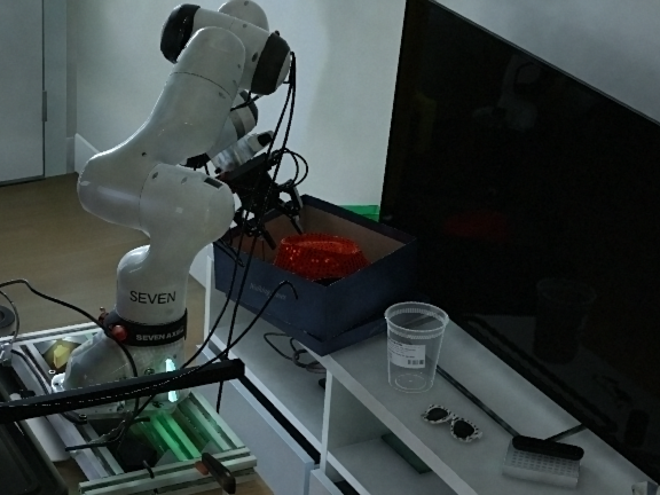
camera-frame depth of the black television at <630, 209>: 2.9 meters
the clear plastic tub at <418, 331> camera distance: 3.1 meters
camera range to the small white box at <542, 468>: 2.9 meters
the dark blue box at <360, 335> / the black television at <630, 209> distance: 0.7 meters
